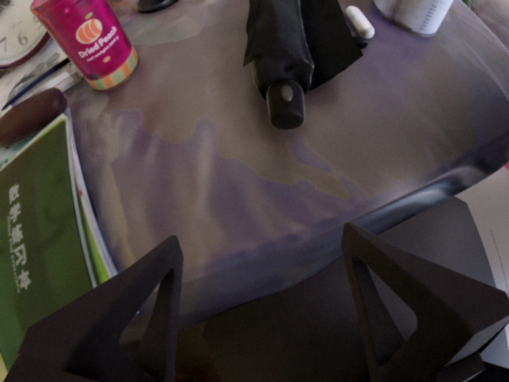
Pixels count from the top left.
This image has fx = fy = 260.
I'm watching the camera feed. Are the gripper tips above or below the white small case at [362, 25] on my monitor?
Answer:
In the photo, the gripper tips are below the white small case at [362, 25].
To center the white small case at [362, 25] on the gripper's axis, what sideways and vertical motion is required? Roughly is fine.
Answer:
The in-plane displacement from the gripper axis to the white small case at [362, 25] amounts to 16cm right and 13cm up.
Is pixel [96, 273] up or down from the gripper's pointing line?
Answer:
For pointing at pixel [96, 273], the required vertical shift in the gripper's own frame is down.
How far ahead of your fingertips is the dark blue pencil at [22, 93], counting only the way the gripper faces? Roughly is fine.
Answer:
The forward distance from the fingertips along the gripper's pointing direction to the dark blue pencil at [22, 93] is 23cm.
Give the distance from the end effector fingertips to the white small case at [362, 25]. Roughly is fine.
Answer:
From the end effector fingertips to the white small case at [362, 25] it is 34cm.
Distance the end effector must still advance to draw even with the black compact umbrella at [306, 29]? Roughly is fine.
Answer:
The gripper's remaining advance to be level with the black compact umbrella at [306, 29] is 26cm.
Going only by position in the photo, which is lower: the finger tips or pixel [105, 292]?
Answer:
In the photo, pixel [105, 292] appears lower than the finger tips.
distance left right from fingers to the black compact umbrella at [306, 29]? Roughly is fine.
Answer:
The left/right displacement of the black compact umbrella at [306, 29] relative to the tool tip is 7cm right.
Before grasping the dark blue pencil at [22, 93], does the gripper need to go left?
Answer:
yep
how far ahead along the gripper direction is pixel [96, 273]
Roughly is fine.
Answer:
Ignoring sideways offset, pixel [96, 273] is ahead of the fingertips along the gripper's pointing direction by 5cm.
